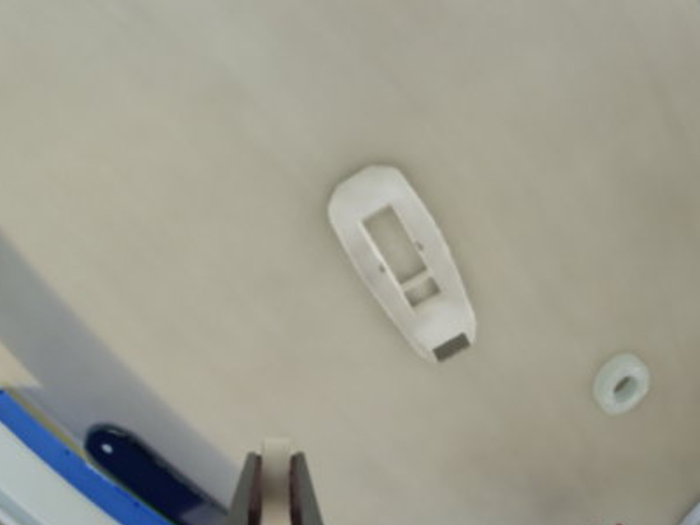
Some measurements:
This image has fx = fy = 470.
From the lens, the clear tape roll near (622, 398) is about 33.7 cm away.
From the lens, the spot at pixel (201, 515) is about 36.9 cm away.
From the lens, the white tape dispenser near (390, 260) is about 28.6 cm away.
From the lens, the spot at pixel (449, 297) is about 26.8 cm away.
